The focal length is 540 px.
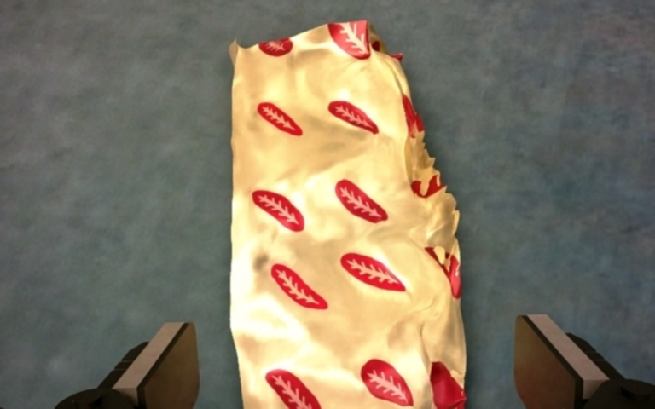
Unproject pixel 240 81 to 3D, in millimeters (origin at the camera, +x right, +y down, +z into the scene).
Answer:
(-35, -50, 219)

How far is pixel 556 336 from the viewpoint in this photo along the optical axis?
12.6 centimetres

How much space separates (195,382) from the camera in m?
0.145

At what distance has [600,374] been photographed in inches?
4.24

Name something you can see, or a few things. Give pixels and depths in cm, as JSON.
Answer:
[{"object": "snack package", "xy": [350, 166], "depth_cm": 20.4}]

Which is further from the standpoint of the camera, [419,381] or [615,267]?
[615,267]

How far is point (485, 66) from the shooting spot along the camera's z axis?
0.252m

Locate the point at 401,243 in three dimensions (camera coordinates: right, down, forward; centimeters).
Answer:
(2.6, 1.4, 19.3)

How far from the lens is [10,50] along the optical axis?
26.6 centimetres

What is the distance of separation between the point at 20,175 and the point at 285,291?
0.141 m

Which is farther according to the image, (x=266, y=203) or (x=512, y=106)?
(x=512, y=106)

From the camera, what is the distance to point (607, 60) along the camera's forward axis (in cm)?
25.1

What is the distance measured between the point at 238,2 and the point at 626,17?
0.189m

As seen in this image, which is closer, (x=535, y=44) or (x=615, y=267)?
(x=615, y=267)

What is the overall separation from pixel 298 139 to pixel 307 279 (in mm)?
56

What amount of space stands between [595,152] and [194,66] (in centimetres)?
18.5

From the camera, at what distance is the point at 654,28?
25.7cm

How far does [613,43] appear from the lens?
10.02 inches
